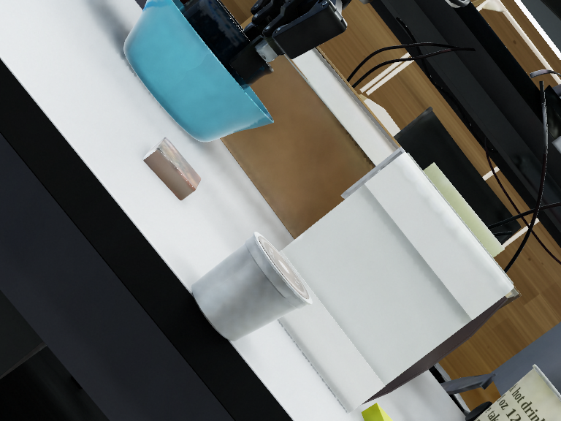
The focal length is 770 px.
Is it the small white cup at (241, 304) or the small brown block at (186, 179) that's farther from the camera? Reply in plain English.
My answer is the small brown block.
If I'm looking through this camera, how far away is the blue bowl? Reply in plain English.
Approximately 68.3 centimetres.
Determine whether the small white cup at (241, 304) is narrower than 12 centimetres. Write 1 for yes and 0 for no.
1
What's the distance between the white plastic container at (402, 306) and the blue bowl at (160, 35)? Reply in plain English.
About 33.6 centimetres apart.
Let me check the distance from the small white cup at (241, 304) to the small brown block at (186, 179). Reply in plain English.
Approximately 14.8 centimetres.
